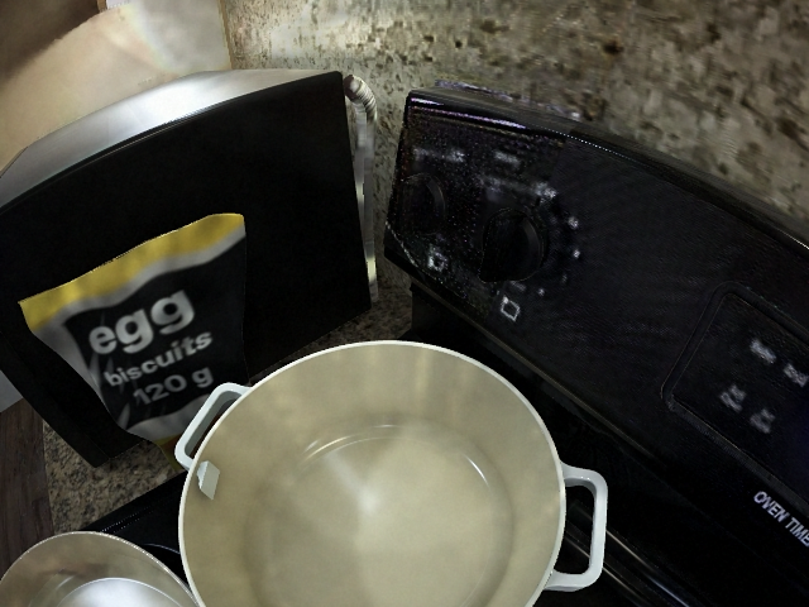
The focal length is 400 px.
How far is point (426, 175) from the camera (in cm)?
26.3
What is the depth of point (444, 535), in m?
0.29
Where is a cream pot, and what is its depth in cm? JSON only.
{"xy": [473, 462], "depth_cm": 33.4}
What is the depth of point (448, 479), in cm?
32.6
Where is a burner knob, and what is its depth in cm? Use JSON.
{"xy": [522, 237], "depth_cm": 21.4}
